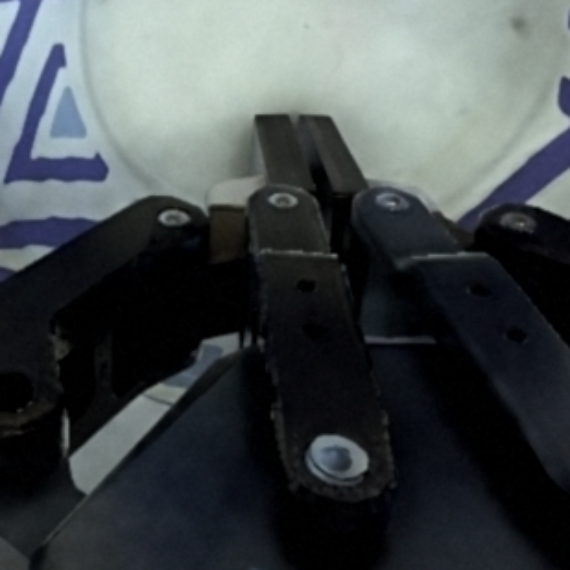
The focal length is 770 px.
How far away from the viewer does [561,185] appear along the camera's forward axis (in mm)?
168

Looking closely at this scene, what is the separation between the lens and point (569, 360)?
9.6 centimetres

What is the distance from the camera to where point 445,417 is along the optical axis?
0.095 meters

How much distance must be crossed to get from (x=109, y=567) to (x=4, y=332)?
0.033 m

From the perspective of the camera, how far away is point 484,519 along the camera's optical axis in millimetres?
83

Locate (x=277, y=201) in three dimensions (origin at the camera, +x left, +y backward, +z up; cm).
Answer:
(0.2, -12.6, 1.4)

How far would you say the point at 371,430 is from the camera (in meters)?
0.082

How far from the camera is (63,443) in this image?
0.285 feet

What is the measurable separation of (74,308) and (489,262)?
5.5 centimetres

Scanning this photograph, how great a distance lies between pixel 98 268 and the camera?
0.106m

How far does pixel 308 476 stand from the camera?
0.076m

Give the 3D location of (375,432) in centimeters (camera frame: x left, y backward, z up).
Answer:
(-0.8, -8.2, -1.4)

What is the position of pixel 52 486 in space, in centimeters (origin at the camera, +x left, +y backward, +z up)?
(2.6, -8.6, -2.2)

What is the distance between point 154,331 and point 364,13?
0.265 feet

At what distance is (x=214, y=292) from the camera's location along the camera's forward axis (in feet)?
0.414
